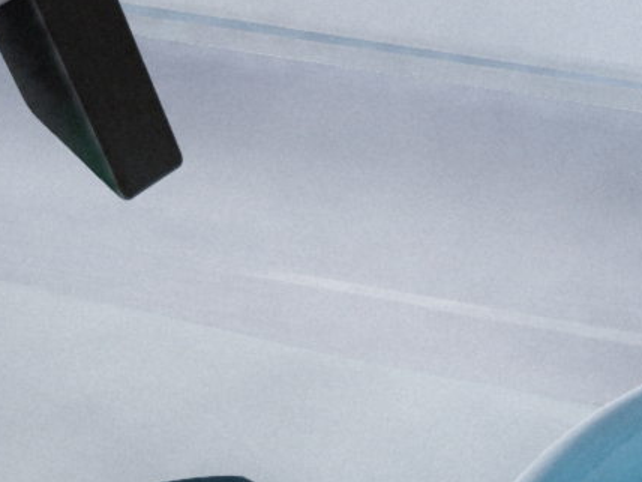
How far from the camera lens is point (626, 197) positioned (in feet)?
1.85

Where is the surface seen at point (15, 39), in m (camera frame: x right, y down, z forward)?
(-0.029, -0.019, 0.193)

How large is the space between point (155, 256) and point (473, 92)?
0.386 feet

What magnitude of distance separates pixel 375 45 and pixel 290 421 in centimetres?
12.2

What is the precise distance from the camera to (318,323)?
59.8cm

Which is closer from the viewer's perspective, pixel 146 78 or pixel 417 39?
pixel 146 78

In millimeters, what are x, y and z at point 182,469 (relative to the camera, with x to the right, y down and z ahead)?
(-38, 62, 543)

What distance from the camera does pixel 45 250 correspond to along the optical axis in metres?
0.62

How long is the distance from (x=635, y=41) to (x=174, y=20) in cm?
11.8

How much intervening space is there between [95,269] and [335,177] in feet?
0.27

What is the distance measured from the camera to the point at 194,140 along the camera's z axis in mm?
599

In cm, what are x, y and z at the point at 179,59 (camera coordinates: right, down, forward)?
(-4.1, -5.3, 58.7)

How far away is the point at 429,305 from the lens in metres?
0.59

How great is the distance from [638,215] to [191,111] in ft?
0.45

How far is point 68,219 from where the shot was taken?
62.4 cm

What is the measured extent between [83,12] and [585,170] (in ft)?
1.30

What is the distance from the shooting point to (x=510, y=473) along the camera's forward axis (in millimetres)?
541

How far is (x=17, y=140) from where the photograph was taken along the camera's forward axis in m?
0.62

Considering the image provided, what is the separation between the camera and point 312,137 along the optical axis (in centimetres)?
58.6
